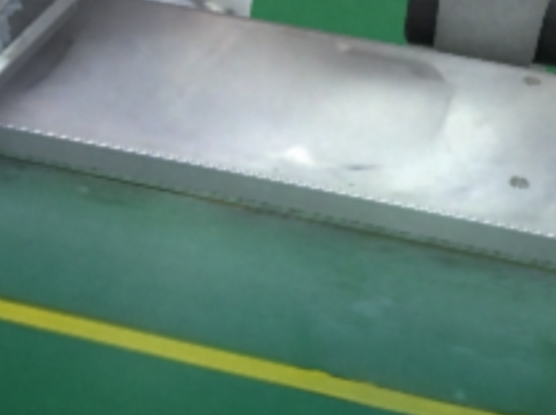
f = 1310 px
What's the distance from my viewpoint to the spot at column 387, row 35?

~265.8 centimetres

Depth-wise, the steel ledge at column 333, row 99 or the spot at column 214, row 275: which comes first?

the spot at column 214, row 275

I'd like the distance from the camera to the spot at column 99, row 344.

~87.1 centimetres

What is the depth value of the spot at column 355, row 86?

~109.6 centimetres

